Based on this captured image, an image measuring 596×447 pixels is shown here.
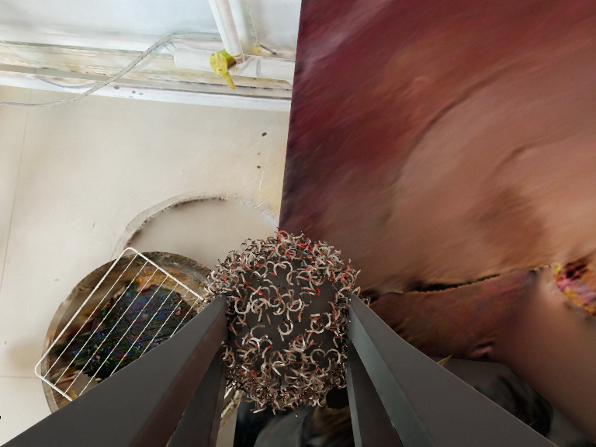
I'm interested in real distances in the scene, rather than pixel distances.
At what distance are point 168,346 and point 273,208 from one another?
726mm

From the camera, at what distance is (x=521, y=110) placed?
214 mm

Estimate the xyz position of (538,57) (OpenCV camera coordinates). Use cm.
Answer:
(14.9, -10.4, 22.0)

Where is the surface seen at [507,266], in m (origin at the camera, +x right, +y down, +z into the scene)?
(0.119, 0.024, 0.201)

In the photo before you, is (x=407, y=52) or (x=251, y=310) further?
(x=407, y=52)

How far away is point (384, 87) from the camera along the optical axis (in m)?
0.217

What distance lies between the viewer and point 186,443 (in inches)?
3.48

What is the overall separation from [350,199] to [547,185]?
0.116m

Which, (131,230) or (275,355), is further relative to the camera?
(131,230)

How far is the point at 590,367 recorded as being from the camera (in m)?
0.194

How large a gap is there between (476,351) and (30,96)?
102.4 centimetres

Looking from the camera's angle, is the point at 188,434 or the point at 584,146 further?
the point at 584,146

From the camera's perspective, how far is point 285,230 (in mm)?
204

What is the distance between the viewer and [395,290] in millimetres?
199

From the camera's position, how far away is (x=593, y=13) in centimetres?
22.5

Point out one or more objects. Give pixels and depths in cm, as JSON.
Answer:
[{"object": "grey cable", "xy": [171, 37], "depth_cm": 61.2}]

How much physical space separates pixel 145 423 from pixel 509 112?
241 millimetres

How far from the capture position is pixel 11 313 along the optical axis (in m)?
0.757
